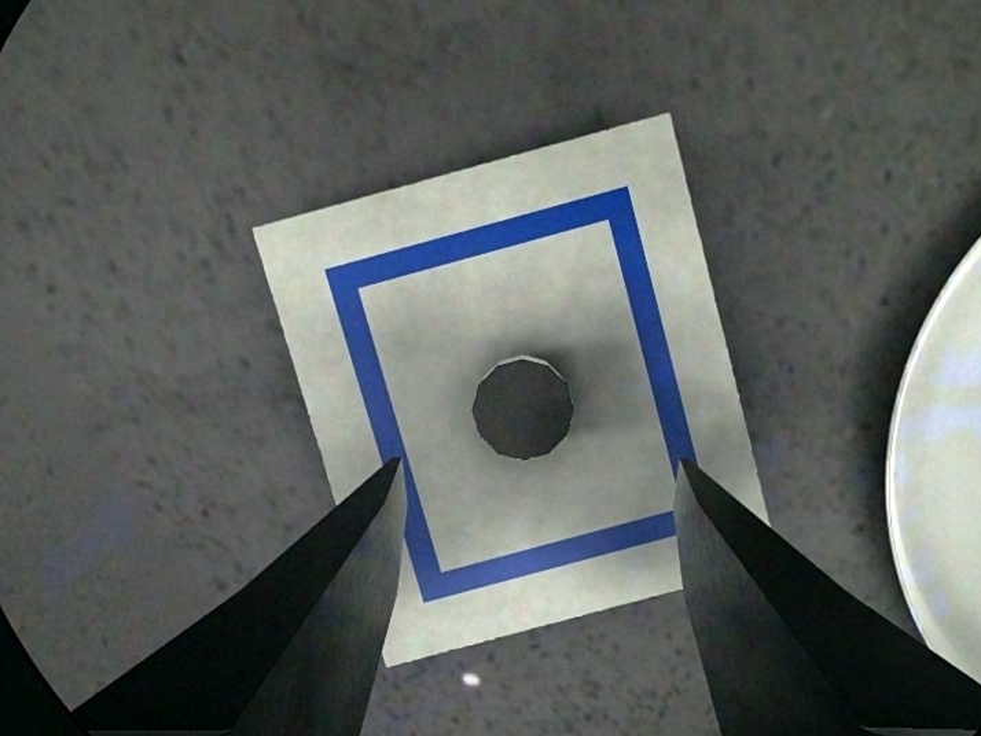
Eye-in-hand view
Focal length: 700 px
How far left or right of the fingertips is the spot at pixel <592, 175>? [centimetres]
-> 1.2 cm right.
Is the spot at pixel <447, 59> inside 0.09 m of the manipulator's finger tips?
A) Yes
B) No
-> B
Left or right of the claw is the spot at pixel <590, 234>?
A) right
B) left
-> A
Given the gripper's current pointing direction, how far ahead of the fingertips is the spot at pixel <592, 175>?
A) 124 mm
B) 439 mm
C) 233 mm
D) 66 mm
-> D
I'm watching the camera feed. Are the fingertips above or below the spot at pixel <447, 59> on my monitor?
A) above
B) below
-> B
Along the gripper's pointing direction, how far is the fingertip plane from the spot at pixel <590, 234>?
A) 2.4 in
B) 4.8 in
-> A
